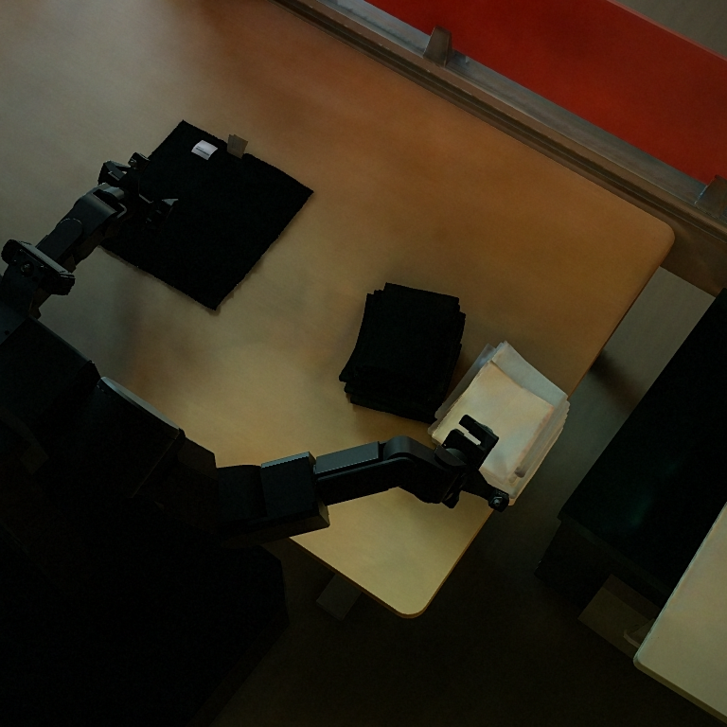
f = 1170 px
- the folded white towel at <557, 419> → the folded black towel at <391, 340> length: 0.3 metres
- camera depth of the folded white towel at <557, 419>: 2.0 metres
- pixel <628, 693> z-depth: 2.6 metres
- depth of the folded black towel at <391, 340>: 2.0 metres
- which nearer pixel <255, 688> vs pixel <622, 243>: pixel <622, 243>
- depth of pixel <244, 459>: 2.0 metres
